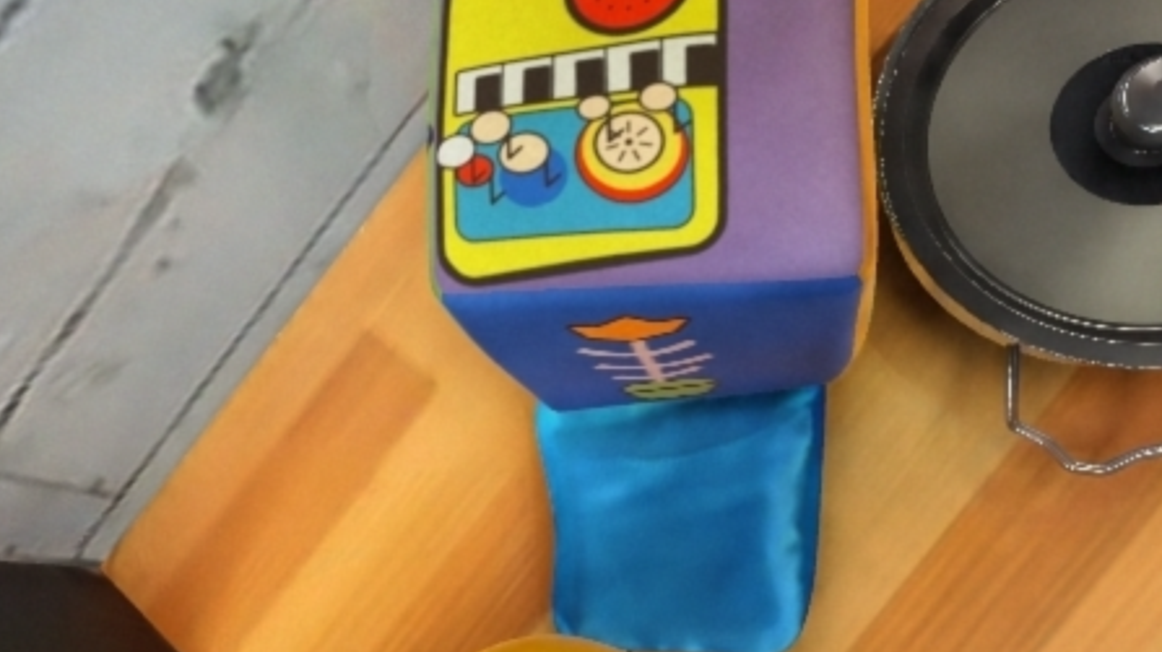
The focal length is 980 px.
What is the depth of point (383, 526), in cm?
26.4
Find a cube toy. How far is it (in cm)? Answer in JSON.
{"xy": [690, 401], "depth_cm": 23.7}
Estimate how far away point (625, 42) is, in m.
0.177
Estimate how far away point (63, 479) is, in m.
0.252
